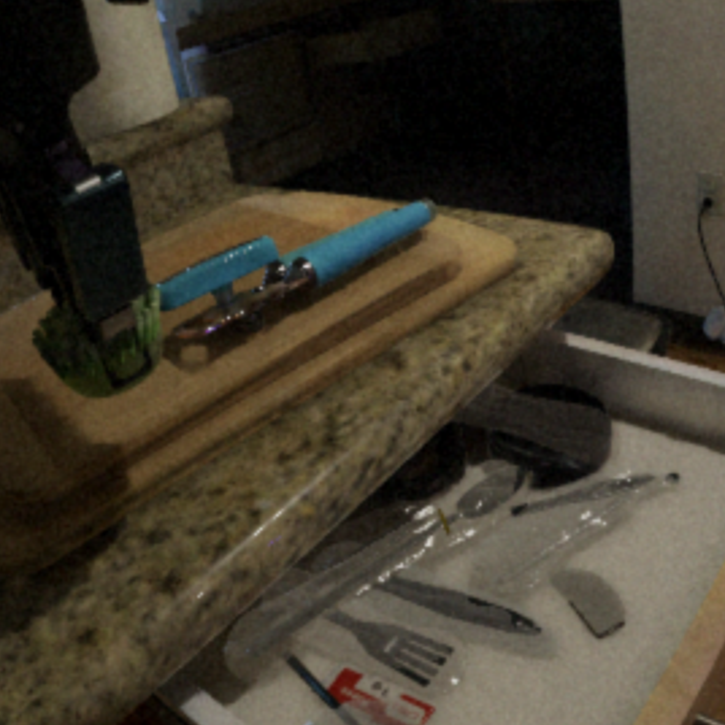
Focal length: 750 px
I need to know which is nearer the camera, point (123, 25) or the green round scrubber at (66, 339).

It looks like the green round scrubber at (66, 339) is nearer.

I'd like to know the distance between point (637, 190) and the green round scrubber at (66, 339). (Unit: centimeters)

Estimated: 173.4 centimeters.

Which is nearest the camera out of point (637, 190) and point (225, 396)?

Point (225, 396), by the look of it.

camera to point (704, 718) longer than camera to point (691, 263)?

No.

